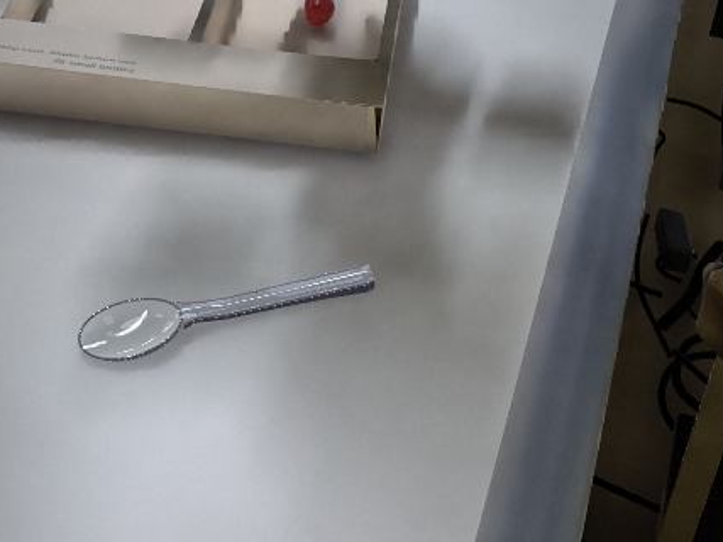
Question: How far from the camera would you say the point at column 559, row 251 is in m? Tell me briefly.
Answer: Approximately 0.60 m.

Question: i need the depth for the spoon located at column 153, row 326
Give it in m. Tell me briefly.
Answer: Close to 0.55 m.

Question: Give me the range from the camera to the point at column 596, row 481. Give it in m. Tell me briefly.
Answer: Estimated at 1.46 m.

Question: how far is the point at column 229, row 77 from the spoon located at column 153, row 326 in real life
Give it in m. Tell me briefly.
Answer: Roughly 0.14 m in a straight line.

